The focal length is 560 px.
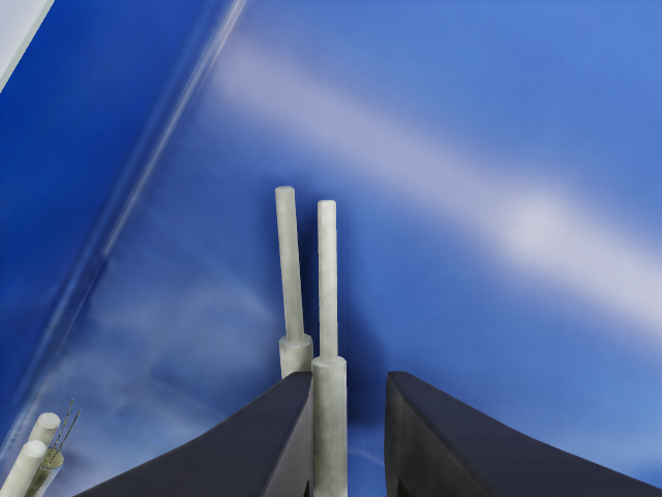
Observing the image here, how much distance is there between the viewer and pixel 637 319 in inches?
3.08

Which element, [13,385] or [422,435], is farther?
[13,385]

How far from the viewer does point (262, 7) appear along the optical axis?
66mm

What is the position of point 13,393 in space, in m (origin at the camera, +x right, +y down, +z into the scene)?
(-0.045, 0.021, 0.078)

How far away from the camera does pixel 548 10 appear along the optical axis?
6.6 cm

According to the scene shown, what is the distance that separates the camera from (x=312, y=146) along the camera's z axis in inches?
2.80

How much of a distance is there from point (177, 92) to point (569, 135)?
49 millimetres

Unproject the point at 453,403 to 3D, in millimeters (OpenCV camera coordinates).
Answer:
(12, 15, 55)

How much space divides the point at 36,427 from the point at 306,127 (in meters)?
0.047

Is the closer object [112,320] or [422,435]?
[422,435]

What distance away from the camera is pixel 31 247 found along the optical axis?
0.063 m

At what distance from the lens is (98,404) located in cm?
8.3

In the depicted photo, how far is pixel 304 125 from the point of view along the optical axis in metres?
0.070

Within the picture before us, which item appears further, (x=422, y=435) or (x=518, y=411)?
(x=518, y=411)

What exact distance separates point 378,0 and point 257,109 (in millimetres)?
19

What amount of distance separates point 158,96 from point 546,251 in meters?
0.054

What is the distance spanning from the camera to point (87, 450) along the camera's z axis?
85 mm
